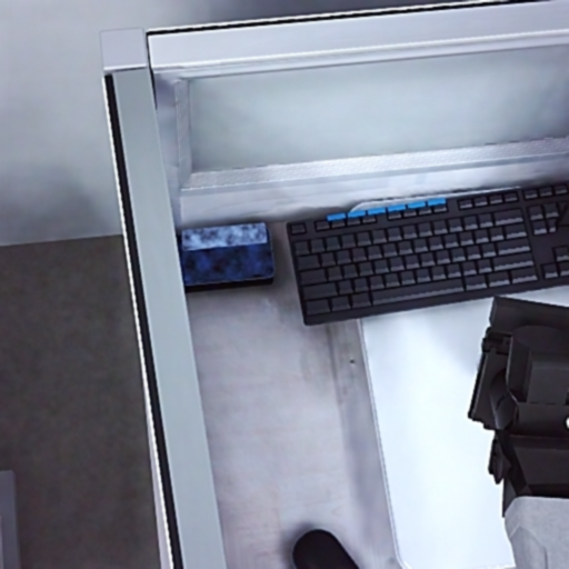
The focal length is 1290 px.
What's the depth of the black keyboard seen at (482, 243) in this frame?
approx. 5.0 ft
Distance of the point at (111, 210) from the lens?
approx. 7.5 ft
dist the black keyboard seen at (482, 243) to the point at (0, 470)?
approx. 3.5 ft
